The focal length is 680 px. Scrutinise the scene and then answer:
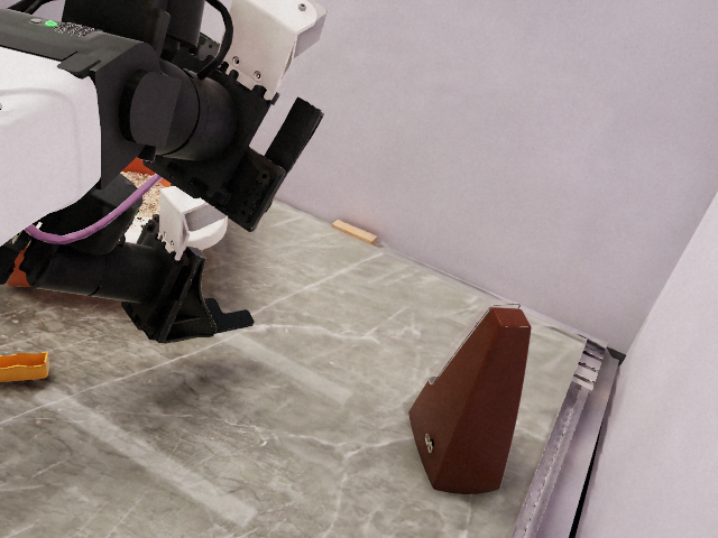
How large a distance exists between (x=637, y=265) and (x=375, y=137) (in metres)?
0.420

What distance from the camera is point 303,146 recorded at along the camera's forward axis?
0.475 m

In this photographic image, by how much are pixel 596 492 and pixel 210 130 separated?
1.972ft

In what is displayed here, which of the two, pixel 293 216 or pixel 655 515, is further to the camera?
pixel 293 216

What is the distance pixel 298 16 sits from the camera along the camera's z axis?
0.444 m

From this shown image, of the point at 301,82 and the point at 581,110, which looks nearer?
the point at 581,110

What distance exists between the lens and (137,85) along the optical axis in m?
0.298

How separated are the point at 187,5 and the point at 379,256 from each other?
70.6 centimetres

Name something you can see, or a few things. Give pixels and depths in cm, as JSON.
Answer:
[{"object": "brown metronome", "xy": [478, 410], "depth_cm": 65.6}, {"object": "small wooden block", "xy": [348, 228], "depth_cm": 109.0}, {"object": "yellow litter scoop", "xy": [33, 362], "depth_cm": 72.3}]

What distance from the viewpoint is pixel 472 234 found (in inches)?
40.23

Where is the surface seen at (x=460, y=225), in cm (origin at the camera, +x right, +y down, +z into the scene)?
(15.4, -6.6, 102.5)

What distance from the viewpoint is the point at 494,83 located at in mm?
910

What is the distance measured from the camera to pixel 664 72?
80.9cm

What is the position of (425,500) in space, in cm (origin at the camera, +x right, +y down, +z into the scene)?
(6.8, 23.6, 68.8)

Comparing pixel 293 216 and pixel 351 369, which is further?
pixel 293 216

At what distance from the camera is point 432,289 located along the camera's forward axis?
100.1 centimetres

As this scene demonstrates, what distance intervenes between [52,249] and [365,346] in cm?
41.3

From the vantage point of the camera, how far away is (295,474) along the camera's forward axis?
0.683 meters
